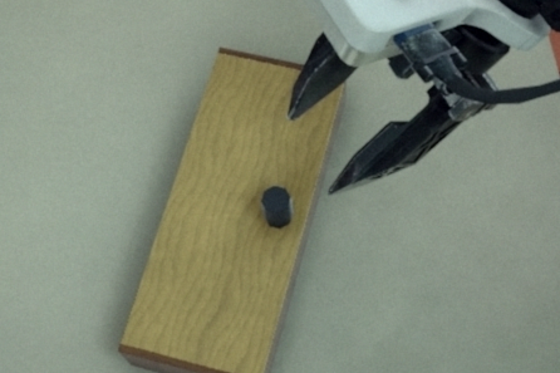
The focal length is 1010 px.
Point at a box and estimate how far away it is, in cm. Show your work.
Pixel: (220, 317)
Opposite edges: (168, 201), (307, 240)
Span in the image = √((307 − 168)² + (240 − 201)²) = 144 px
Physical span ≈ 7.5 cm
Depth = focal length × physical span ÷ span in the image = 1010 × 7.5 ÷ 144 = 52.6 cm
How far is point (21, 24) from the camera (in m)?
0.611
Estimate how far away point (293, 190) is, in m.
0.521
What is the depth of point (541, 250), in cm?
53.4
